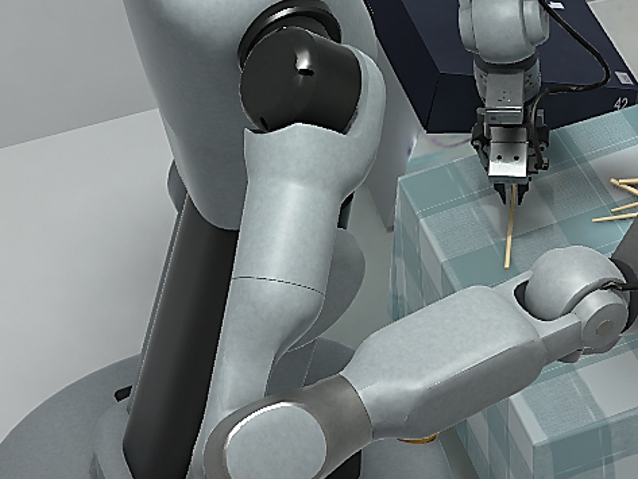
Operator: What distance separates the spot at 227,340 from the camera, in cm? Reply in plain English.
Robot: From the viewpoint of this photo, the spot at 227,340 is 218cm away.
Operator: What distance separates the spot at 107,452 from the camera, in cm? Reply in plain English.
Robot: From the viewpoint of this photo, the spot at 107,452 is 289cm away.
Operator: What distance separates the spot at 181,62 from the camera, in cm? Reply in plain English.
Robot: From the viewpoint of this photo, the spot at 181,62 is 231cm away.
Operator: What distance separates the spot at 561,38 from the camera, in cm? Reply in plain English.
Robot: From the viewpoint of this photo, the spot at 561,38 is 360cm away.
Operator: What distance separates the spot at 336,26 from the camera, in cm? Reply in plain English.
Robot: From the viewpoint of this photo, the spot at 336,26 is 229cm away.
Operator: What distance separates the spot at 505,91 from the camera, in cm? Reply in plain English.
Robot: From the viewpoint of this photo, the spot at 505,91 is 274cm away.
